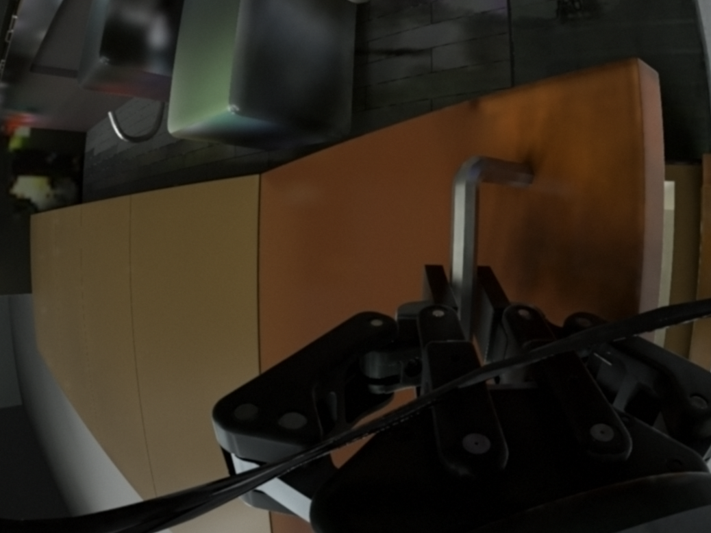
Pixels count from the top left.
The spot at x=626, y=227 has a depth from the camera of thirteen centimetres.
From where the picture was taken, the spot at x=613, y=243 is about thirteen centimetres away.
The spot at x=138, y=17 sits seventy centimetres from the camera.
